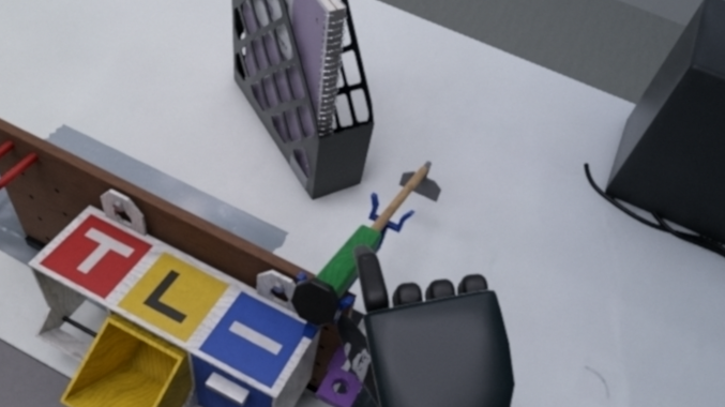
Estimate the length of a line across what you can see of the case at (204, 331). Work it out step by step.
True span ≈ 24.6 cm
Edges: (49, 244), (304, 387)
Span in the image = √((304 − 49)² + (387 − 244)²) = 292 px
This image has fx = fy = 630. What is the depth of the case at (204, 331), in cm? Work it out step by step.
Distance = focal length × true span ÷ span in the image = 630 × 24.6 ÷ 292 = 53.1 cm
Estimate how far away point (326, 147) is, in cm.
71.9
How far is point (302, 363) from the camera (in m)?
0.52
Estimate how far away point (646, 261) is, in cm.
80.4
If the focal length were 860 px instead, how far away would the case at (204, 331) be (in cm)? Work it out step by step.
Distance = focal length × true span ÷ span in the image = 860 × 24.6 ÷ 292 = 72.5 cm
